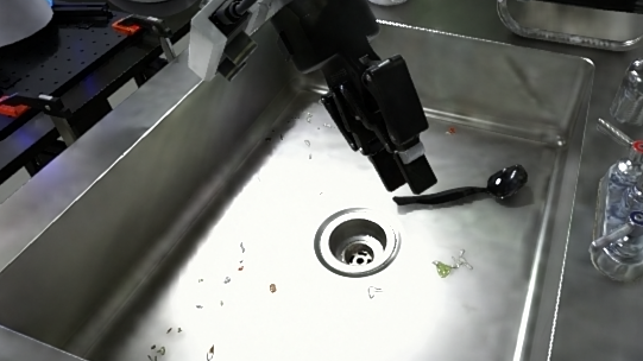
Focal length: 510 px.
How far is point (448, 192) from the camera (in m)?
0.791
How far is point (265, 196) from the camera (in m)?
0.808
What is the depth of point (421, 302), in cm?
67.6
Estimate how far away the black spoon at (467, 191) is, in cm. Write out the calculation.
Real span ≈ 17.0 cm
Endpoints: (421, 204), (527, 176)
Span in the image = √((527 - 421)² + (204 - 176)²) = 110 px
Distance = focal length × real span / span in the image = 510 × 17.0 / 110 = 78.8 cm
